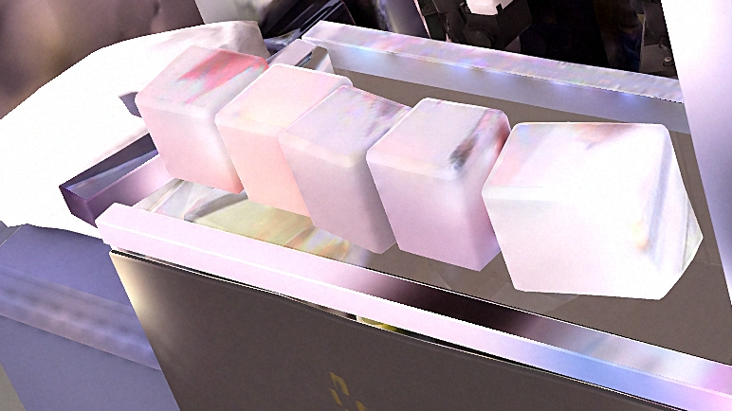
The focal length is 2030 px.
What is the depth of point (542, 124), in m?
2.150
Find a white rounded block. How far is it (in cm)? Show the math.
Location: (621, 223)
Edge pixels: (485, 205), (692, 210)
Size in the image = √((692 − 485)² + (210 − 205)²) = 207 px
True size ≈ 22.4 cm
Distance from the camera = focal length × true size / size in the image = 2030 × 22.4 / 207 = 219.7 cm
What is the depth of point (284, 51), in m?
2.723
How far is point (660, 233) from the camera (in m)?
2.065
